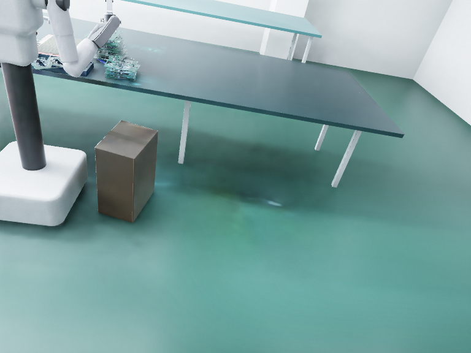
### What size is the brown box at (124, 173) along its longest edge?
Approx. 0.61 m

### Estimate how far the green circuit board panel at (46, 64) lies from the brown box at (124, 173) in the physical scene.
Approx. 0.77 m

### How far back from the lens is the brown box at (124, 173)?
Approx. 1.98 m

